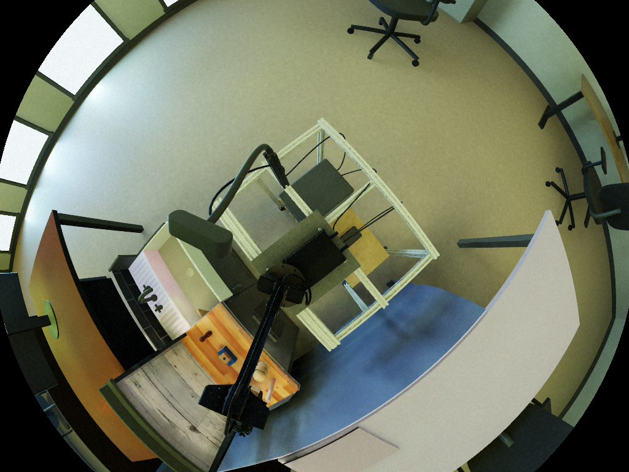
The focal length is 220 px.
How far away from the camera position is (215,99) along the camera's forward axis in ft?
4.085

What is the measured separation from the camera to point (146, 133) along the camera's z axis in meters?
1.243

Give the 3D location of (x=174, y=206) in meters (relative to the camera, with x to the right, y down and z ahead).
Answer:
(-0.889, -0.189, 1.208)

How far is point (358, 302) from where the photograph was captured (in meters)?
0.712

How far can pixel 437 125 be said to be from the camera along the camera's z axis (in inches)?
48.06

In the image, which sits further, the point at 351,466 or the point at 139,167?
the point at 139,167

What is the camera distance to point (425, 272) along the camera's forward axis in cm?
117.3

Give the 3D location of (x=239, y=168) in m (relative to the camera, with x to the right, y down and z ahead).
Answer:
(-0.442, -0.395, 1.214)

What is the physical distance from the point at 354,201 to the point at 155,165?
1428 mm

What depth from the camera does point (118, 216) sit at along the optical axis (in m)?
1.211

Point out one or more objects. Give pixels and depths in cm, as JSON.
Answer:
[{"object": "flat beige-grey panel", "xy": [352, 452], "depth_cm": 43.7}]

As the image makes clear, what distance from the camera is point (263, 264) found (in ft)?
1.892

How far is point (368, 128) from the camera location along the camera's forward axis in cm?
122.0

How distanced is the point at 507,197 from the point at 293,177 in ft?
5.068

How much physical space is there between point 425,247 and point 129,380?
0.904 meters

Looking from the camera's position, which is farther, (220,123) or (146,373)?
(220,123)

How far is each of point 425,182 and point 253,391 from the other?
1339mm

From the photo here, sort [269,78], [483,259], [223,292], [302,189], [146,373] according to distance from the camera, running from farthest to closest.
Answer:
[269,78] → [483,259] → [302,189] → [223,292] → [146,373]
